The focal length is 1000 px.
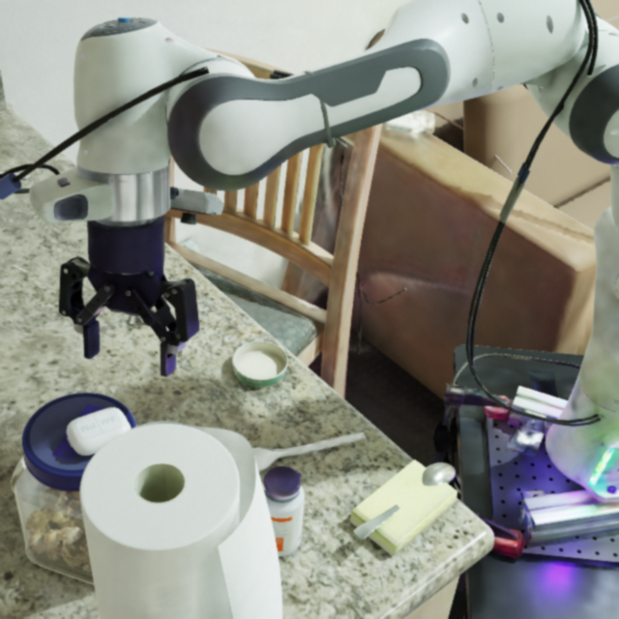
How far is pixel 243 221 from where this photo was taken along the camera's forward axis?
200.3 centimetres

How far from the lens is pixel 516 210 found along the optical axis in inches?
84.39

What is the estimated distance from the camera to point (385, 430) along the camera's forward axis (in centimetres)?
257.2

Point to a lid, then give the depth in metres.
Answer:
(263, 368), 1.342 metres

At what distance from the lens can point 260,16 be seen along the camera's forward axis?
6.954ft

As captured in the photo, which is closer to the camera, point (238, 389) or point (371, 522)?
point (371, 522)

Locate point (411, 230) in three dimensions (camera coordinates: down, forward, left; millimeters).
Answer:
(-184, 2343, -239)

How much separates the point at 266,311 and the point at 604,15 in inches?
50.84

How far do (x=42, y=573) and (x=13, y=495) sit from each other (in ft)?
0.382

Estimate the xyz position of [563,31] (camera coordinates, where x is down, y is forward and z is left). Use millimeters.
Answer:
(-261, 940, -239)

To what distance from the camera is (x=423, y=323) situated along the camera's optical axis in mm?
2445

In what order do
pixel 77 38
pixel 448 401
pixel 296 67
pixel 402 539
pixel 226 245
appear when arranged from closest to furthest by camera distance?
pixel 402 539
pixel 448 401
pixel 77 38
pixel 296 67
pixel 226 245

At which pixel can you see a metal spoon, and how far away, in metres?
[430, 478], 1.187 metres

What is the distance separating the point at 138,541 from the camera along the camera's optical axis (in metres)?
0.790

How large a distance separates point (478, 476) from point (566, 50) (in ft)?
2.468

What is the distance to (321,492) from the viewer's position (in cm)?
119.1

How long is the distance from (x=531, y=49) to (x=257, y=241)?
3.686 ft

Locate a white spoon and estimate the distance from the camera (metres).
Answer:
[269,457], 1.214 metres

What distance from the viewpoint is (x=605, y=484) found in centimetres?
141.7

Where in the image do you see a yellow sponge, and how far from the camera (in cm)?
[428, 506], 116.0 cm

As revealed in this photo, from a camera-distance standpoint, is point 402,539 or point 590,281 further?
point 590,281
